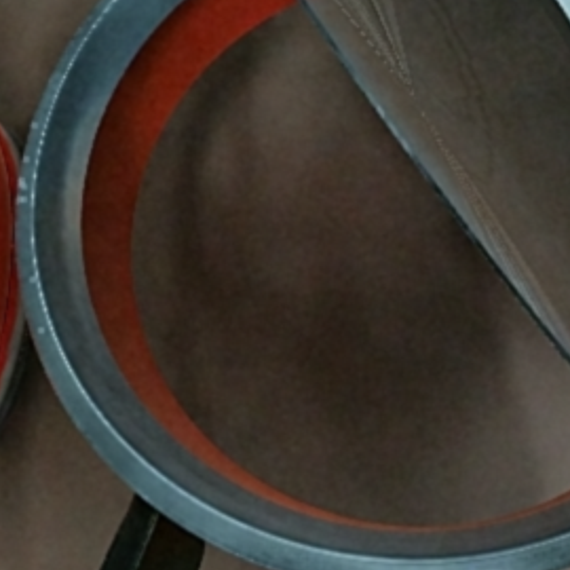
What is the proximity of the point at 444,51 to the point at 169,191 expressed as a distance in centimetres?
17.3

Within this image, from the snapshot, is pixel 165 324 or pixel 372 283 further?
pixel 165 324

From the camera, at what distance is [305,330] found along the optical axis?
0.189 m

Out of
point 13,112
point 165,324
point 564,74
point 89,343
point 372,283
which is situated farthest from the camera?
point 13,112

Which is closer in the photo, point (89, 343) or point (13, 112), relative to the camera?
point (89, 343)

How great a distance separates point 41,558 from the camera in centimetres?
21.4

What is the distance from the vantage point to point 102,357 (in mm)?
104

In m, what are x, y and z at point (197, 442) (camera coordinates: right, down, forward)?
(-0.022, 0.036, 0.125)

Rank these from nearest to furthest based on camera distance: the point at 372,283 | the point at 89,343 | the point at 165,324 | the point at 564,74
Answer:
1. the point at 564,74
2. the point at 89,343
3. the point at 372,283
4. the point at 165,324

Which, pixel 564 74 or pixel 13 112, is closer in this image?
pixel 564 74

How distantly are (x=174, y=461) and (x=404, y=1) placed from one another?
7.8 centimetres

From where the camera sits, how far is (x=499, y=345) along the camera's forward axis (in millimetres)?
168

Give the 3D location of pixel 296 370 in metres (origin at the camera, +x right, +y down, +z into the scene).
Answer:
(0.004, 0.030, 0.188)

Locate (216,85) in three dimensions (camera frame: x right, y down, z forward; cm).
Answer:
(-3.1, -8.1, 21.4)

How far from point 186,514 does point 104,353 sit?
0.131 feet

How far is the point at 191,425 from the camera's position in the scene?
0.429 feet

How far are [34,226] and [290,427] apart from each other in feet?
0.380

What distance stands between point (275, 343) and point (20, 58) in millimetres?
212

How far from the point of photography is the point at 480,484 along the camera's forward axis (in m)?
0.164

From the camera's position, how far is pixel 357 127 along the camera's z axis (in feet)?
0.635

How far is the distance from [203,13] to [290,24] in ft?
0.246

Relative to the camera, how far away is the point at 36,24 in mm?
256

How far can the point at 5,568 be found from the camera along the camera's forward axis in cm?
22.1
